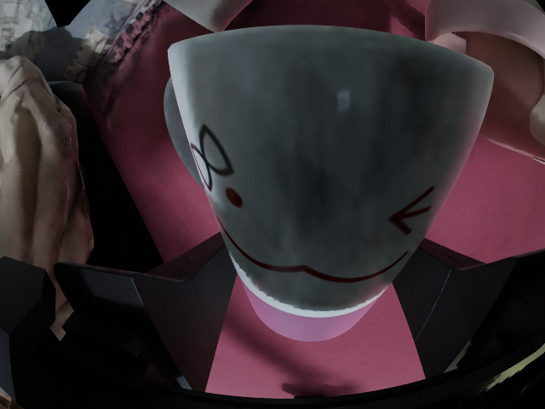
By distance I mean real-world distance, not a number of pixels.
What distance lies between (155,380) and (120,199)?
164 millimetres

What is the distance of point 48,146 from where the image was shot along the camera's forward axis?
91 mm

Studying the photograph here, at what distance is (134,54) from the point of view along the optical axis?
0.415 feet

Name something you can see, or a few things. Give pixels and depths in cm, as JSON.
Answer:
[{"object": "white pink face mug", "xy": [272, 127], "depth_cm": 3.0}]

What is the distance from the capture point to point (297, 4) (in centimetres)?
9.6

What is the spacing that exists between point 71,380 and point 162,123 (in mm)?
144

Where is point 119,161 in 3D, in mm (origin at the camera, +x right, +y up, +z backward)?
(-120, 34, -161)

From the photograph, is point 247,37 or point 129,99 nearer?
point 247,37

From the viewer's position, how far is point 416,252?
0.249ft

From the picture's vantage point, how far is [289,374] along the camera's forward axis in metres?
0.28

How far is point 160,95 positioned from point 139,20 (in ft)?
0.22

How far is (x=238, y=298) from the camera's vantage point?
200 mm

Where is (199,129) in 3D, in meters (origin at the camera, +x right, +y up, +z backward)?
(-0.013, 0.013, -0.039)

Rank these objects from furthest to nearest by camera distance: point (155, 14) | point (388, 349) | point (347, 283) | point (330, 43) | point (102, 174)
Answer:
point (388, 349) > point (102, 174) > point (155, 14) > point (347, 283) > point (330, 43)

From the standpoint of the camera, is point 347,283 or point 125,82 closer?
point 347,283

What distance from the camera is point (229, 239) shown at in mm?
62

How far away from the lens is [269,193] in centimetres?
3.8

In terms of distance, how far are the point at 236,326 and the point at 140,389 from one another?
8.29 inches
